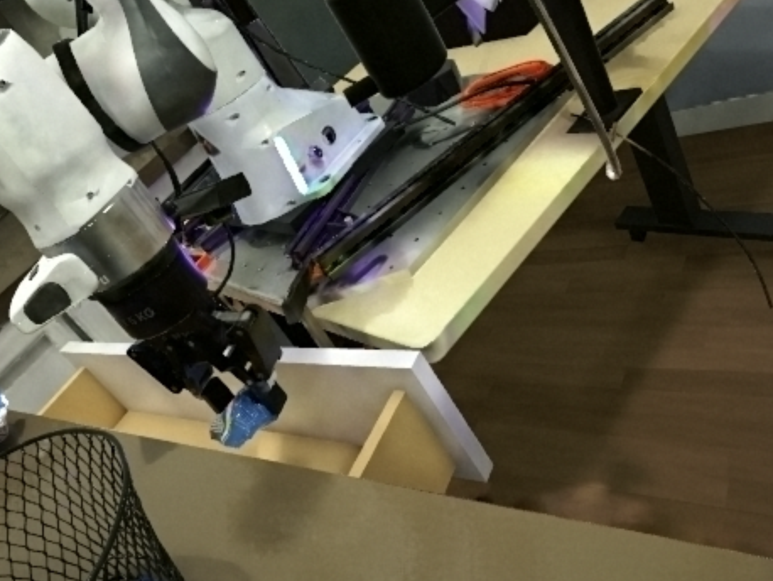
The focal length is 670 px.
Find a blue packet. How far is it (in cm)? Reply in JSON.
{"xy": [248, 411], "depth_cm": 56.3}
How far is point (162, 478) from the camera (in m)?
0.498
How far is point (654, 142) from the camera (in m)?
1.599
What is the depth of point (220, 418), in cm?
57.5
